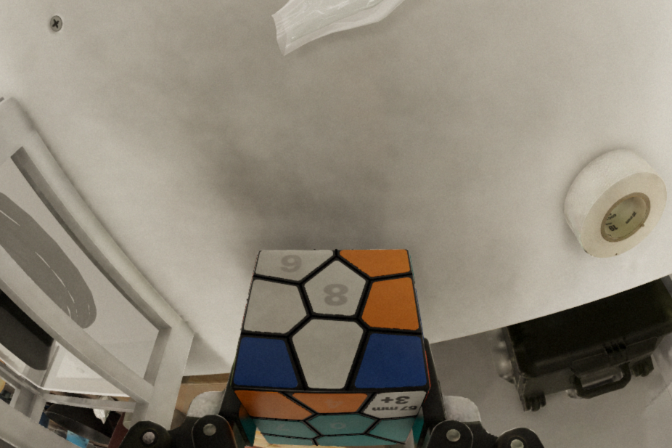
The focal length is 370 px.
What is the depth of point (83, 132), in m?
0.136
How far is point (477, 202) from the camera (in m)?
0.166
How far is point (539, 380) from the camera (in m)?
0.810
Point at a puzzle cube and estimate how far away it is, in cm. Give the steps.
Pixel: (297, 343)
Endpoints: (237, 347), (425, 347)
Size in the image = 425 - 237 = 188 px
Physical size: about 5.7 cm
Distance = focal length * physical size / size in the image = 370 * 5.7 / 188 = 11.2 cm
